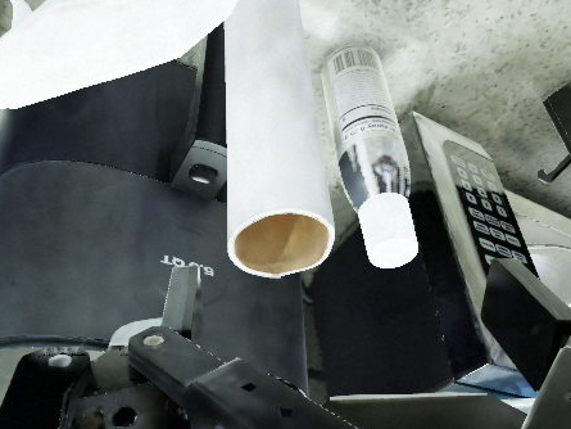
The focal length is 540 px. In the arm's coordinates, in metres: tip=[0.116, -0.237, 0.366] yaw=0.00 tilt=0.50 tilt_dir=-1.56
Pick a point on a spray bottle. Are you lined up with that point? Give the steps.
Spray bottle: at (362, 117)
Where the gripper would land: above the image
Error right in the image ≈ 0.066 m
Error up in the image ≈ -0.122 m
Image right, in the arm's axes = (cos(yaw), sin(yaw)) = (cos(0.00), sin(0.00)) = (1.000, 0.000)
Image up, in the arm's axes = (-sin(yaw), cos(yaw)) = (0.000, 1.000)
Move = error right * image right + error up * image up = 0.066 * (1.000, 0.000) + (-0.122) * (0.000, 1.000) = (0.066, -0.122) m
Goal = tip + move = (0.116, -0.237) + (0.066, -0.122) = (0.182, -0.359) m
Distance to move = sqrt(0.066^2 + (-0.122)^2) = 0.139 m
Lined up (within 0.02 m)? 0.139 >= 0.02, so no
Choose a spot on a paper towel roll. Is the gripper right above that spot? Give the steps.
Paper towel roll: at (286, 188)
Where the gripper would land: above the image
Error right in the image ≈ -0.010 m
Error up in the image ≈ -0.023 m
Image right, in the arm's axes = (cos(yaw), sin(yaw)) = (cos(0.00), sin(0.00)) = (1.000, 0.000)
Image up, in the arm's axes = (-sin(yaw), cos(yaw)) = (0.000, 1.000)
Move = error right * image right + error up * image up = -0.010 * (1.000, 0.000) + (-0.023) * (0.000, 1.000) = (-0.010, -0.023) m
Goal = tip + move = (0.116, -0.237) + (-0.010, -0.023) = (0.106, -0.260) m
Distance to move = sqrt((-0.010)^2 + (-0.023)^2) = 0.025 m
Lined up (within 0.02 m)? 0.025 >= 0.02, so no
